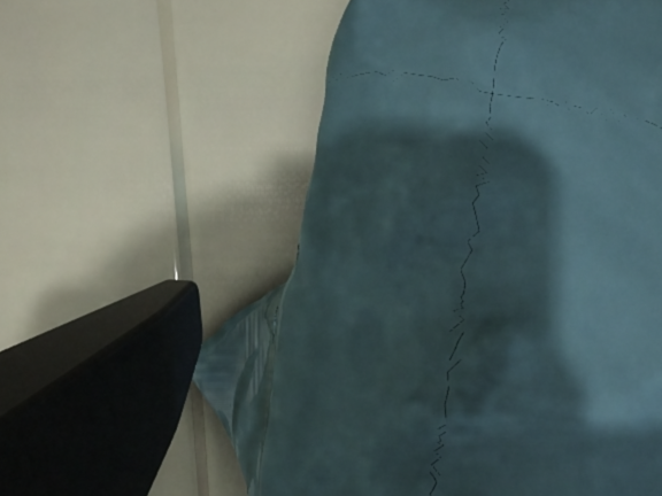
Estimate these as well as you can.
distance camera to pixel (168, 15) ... 227 mm
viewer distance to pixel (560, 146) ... 161 mm
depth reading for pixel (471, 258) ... 154 mm
